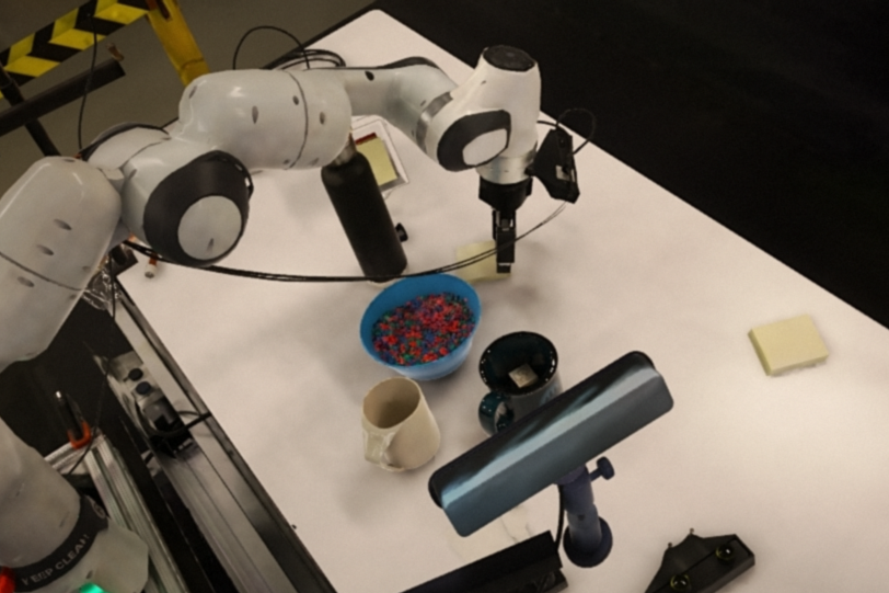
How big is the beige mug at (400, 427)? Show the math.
Actual span ~ 12.4 cm
Edges: (396, 377), (404, 470)
Span in the image = sqrt((404 - 396)**2 + (470 - 377)**2) = 93 px
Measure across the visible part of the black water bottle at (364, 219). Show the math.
Actual span ~ 7.3 cm
Edges: (342, 228), (388, 210)
Span in the image = sqrt((388 - 342)**2 + (228 - 210)**2) = 49 px
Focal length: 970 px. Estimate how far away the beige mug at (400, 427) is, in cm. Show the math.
Depth = focal length * actual span / span in the image = 970 * 12.4 / 93 = 129.3 cm
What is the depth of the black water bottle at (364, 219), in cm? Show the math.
Depth = focal length * actual span / span in the image = 970 * 7.3 / 49 = 144.5 cm
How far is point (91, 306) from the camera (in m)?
2.853
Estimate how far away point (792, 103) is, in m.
2.806
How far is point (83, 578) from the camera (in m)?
1.103
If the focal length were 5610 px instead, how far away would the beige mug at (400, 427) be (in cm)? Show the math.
Depth = focal length * actual span / span in the image = 5610 * 12.4 / 93 = 748.0 cm
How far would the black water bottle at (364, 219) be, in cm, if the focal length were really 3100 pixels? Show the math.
Depth = focal length * actual span / span in the image = 3100 * 7.3 / 49 = 461.8 cm
